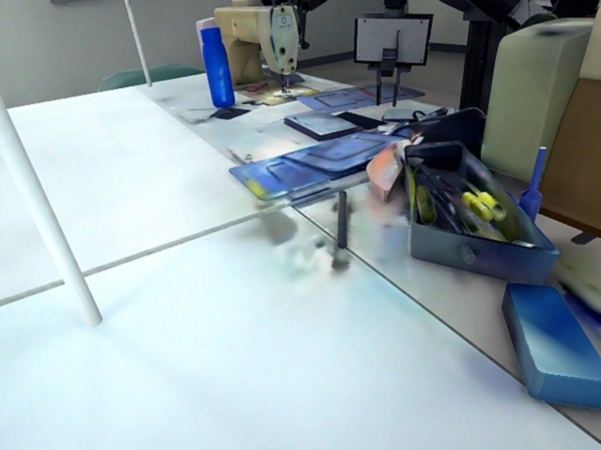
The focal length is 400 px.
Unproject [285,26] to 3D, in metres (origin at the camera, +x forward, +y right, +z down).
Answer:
(1.033, -0.040, -0.512)

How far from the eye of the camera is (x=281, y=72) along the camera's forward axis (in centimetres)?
108.3

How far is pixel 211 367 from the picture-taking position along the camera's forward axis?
333 mm

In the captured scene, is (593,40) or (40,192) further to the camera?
(593,40)

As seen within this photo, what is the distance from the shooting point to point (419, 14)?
2.476 ft

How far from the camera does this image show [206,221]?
0.548m

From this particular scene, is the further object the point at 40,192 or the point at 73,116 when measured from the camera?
the point at 73,116

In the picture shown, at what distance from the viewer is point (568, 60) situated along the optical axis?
0.429 metres

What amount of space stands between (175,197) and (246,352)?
1.156 ft

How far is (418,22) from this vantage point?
2.403 feet

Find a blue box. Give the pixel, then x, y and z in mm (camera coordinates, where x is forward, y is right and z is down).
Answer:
(553, 345), at (284, 180, 86)

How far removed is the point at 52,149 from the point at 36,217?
27.10 inches

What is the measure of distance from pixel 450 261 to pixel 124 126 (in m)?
0.900

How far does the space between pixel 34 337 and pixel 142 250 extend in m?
0.150

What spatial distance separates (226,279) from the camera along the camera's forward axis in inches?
17.03

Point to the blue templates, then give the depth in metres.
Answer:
[340, 147], 0.712 metres

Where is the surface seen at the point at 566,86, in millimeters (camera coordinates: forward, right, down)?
(447, 297, -155)

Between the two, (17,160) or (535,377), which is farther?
(17,160)

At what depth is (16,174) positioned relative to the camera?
0.304 metres
